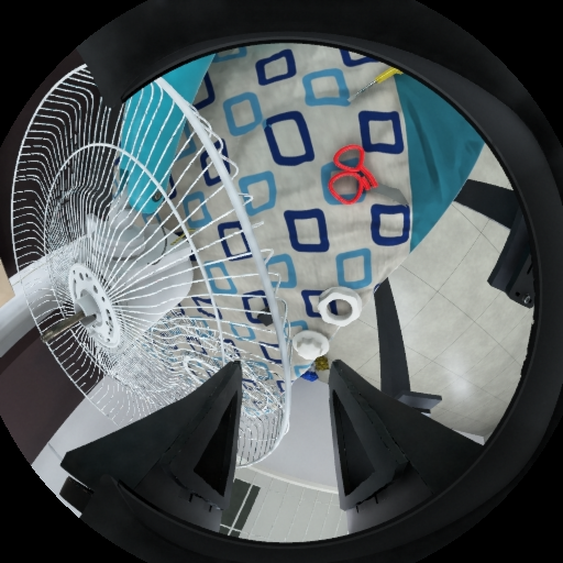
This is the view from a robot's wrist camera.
**Question:** Depth of the red handled scissors at (398, 195) from the viewer? Report lengths in centimetres. Format: JSON
**Answer:** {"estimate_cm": 17.4}

**Question:** Depth of the white ring nut at (321, 302) from the viewer? Report lengths in centimetres. Format: JSON
**Answer:** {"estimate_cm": 25.8}

**Question:** Depth of the white blade cap at (305, 339) from the viewer? Report lengths in centimetres. Format: JSON
**Answer:** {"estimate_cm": 30.1}

**Question:** Depth of point (210, 154) from the viewer? Report lengths in centimetres. Format: JSON
**Answer:** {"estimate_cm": 5.7}

**Question:** Depth of point (353, 135) from the viewer? Report lengths in centimetres. Format: JSON
**Answer:** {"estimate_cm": 16.5}

**Question:** Depth of point (230, 70) from the viewer? Report lengths in centimetres. Format: JSON
**Answer:** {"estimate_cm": 14.8}

**Question:** the depth at point (323, 69)? Report lengths in centimetres. Format: JSON
**Answer:** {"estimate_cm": 13.1}

